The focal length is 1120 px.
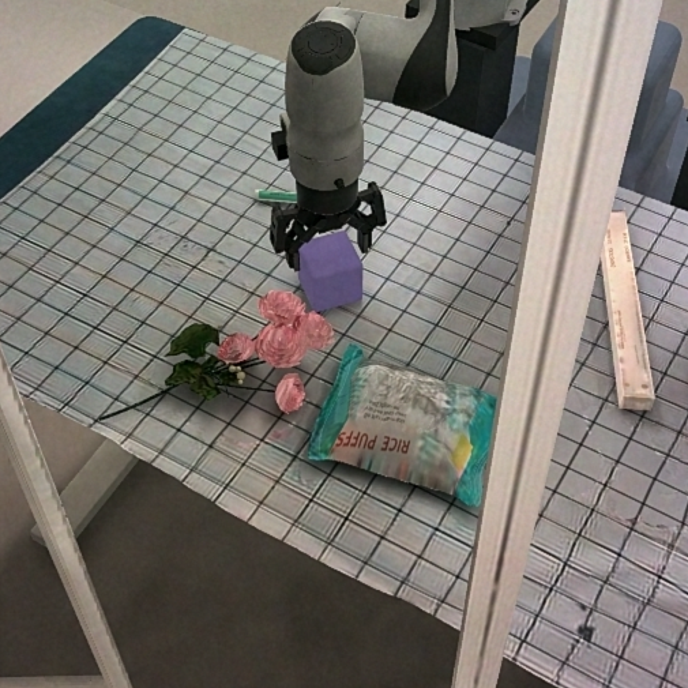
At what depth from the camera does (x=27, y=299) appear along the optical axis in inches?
58.97

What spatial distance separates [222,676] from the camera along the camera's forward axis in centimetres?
186.5

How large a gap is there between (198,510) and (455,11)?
3.238ft

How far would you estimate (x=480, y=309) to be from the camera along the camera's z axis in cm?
148.5

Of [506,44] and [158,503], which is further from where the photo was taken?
[158,503]

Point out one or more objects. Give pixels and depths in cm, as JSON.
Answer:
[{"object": "long white cardboard box", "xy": [632, 372], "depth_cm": 138.5}, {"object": "purple cube", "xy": [327, 286], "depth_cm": 144.6}, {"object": "pink flower bouquet", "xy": [194, 339], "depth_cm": 140.6}, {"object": "snack bag", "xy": [450, 451], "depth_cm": 130.4}]

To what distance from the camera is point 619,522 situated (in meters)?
1.284

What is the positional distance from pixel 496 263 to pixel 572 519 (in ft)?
1.323

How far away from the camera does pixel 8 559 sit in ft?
6.566

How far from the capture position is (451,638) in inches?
75.05

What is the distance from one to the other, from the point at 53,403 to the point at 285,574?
72.6 cm

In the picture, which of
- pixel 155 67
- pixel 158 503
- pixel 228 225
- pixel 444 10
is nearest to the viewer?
pixel 444 10

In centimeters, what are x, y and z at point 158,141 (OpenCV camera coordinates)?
(-28.0, -30.7, 169.6)

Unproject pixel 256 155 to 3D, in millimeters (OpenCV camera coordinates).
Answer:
(-130, -280, 1675)

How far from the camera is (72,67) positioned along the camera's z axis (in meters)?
2.882

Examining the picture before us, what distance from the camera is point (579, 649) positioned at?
118.8cm

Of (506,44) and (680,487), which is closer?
(680,487)

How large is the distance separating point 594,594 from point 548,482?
5.77 inches
